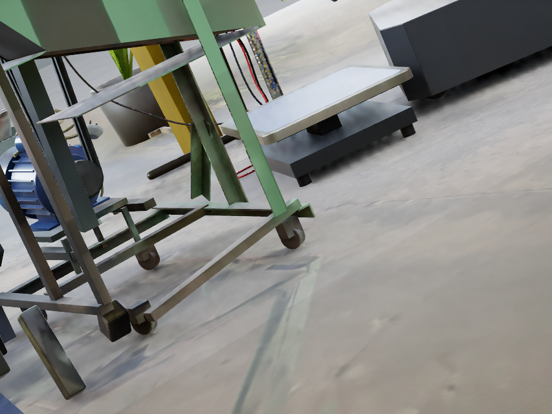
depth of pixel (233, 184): 11.7 ft
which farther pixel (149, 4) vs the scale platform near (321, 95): The scale platform near (321, 95)
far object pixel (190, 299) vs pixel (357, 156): Pixel (357, 156)
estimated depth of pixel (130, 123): 19.2 ft
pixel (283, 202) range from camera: 10.7 ft
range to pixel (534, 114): 12.0 ft
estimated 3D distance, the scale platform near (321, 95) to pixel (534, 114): 2.2 ft
